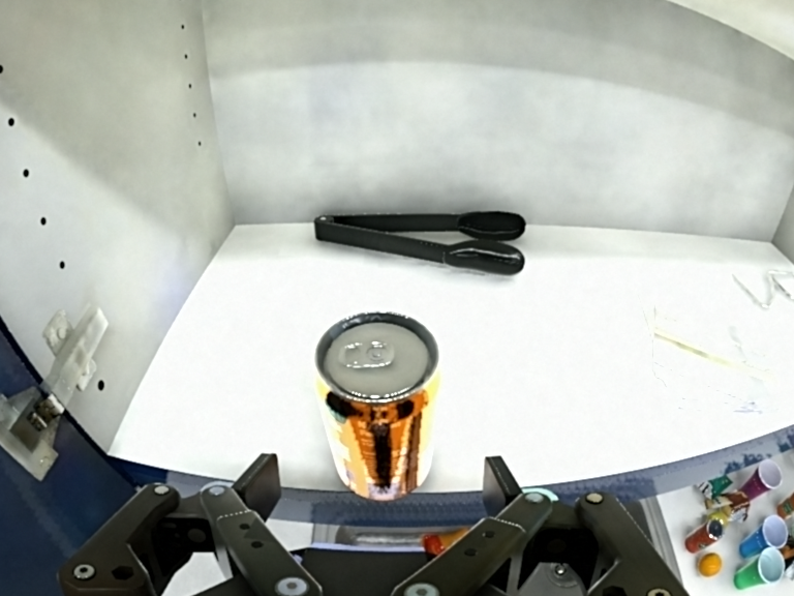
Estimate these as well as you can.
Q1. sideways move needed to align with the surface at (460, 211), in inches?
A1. 3.1 to the right

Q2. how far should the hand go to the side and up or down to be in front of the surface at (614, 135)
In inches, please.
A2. 10.4 to the right, 10.4 up

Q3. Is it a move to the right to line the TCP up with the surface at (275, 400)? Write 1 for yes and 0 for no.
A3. 0

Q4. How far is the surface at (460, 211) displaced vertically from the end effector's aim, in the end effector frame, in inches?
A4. 6.9 up

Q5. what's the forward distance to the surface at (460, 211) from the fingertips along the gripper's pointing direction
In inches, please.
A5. 12.1

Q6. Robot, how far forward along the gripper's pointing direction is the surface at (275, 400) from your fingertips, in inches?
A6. 4.2

